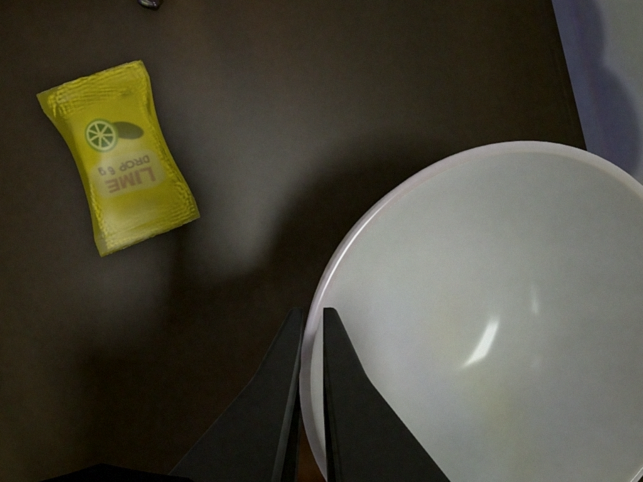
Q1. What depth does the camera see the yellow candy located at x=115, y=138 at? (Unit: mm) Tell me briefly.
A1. Roughly 168 mm from the viewpoint.

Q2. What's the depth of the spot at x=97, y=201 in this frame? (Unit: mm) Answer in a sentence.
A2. I'd estimate 170 mm.

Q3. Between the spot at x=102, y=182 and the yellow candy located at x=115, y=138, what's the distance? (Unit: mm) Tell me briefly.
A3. roughly 16 mm

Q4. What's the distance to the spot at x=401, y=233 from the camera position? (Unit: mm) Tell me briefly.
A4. About 165 mm from the camera.

